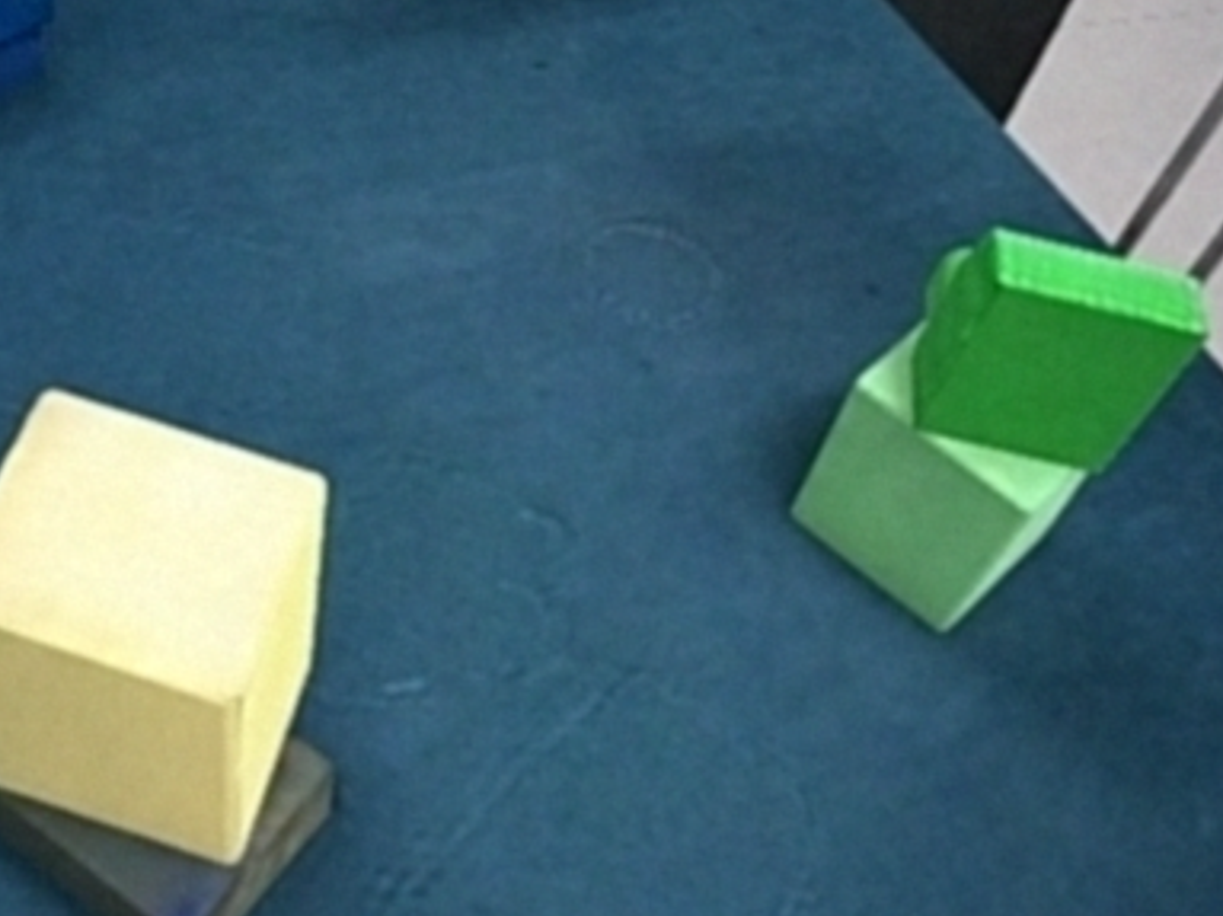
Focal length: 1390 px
1. Does the width of the green toy block near (1080,336) exceed 10 centimetres? True or false?
False
2. What's the depth to the yellow cube near (138,713)? Measure in centimetres.
Roughly 30.5 centimetres
3. Compute the depth of the green toy block near (1080,336) in camera coordinates. Measure in centimetres.
Roughly 39.8 centimetres
